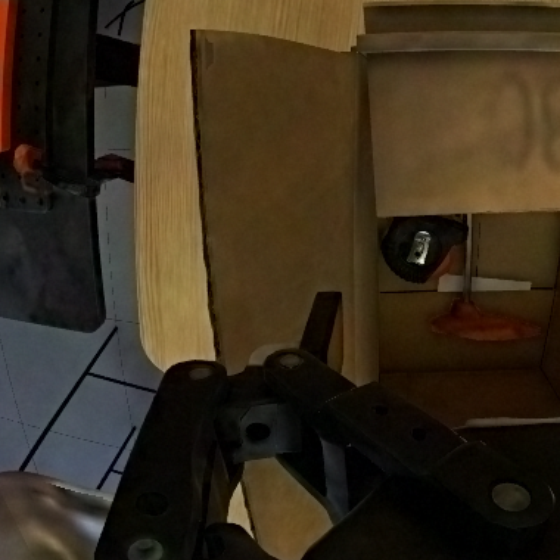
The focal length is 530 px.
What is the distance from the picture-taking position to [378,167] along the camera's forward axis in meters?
0.259

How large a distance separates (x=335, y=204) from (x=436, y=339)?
1.176ft

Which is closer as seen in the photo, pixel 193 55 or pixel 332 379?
pixel 332 379

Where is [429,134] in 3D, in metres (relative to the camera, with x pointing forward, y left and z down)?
(0.249, -0.073, -0.072)

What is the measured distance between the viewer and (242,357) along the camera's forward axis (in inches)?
7.83

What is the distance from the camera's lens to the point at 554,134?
0.236 meters

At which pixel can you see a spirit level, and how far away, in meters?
(0, 25), 0.468 meters

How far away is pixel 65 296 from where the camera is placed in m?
0.601

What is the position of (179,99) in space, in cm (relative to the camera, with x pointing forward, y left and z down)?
(51.7, 10.7, -18.0)

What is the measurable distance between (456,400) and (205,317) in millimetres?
288

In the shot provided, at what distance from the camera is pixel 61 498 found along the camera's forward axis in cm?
116.2

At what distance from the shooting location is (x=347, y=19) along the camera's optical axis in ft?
1.496

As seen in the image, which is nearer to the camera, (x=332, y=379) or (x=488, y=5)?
(x=332, y=379)

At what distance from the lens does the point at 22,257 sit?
0.595m

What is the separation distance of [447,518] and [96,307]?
579 millimetres

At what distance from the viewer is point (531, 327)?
507mm

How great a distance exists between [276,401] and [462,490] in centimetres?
4.9
